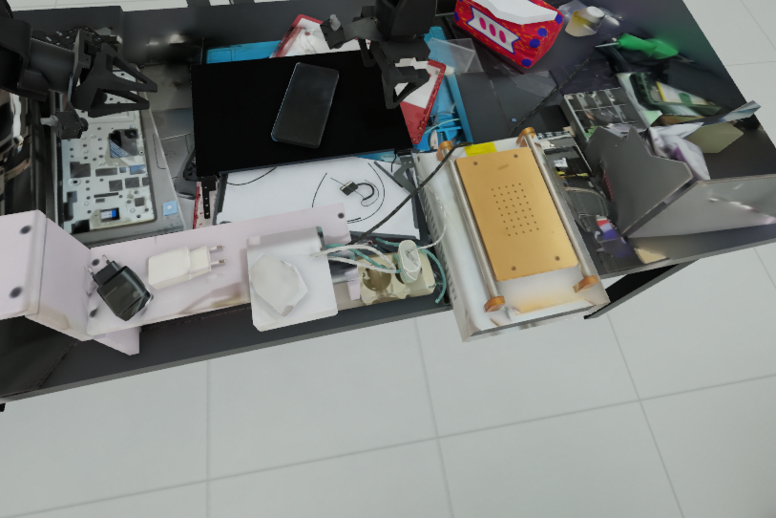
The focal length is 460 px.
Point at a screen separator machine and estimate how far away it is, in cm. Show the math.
Pixel: (525, 214)
Edge pixels: (482, 141), (537, 325)
Span in the image = √((537 − 482)² + (325 − 141)²) = 192 px
True span ≈ 28.2 cm
Depth = focal length × true span ÷ span in the image = 460 × 28.2 ÷ 192 = 67.6 cm
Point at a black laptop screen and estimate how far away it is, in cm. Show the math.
Pixel: (254, 96)
Edge pixels: (194, 142), (403, 115)
Span in the image = √((403 − 194)² + (142 − 115)²) = 211 px
True span ≈ 33.5 cm
Depth = focal length × true span ÷ span in the image = 460 × 33.5 ÷ 211 = 73.0 cm
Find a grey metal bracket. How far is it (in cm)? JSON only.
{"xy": [767, 199], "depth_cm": 66.3}
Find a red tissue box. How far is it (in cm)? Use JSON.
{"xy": [529, 28], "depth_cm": 82.0}
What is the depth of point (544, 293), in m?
0.61
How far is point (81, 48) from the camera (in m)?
0.58
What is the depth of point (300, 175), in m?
0.72
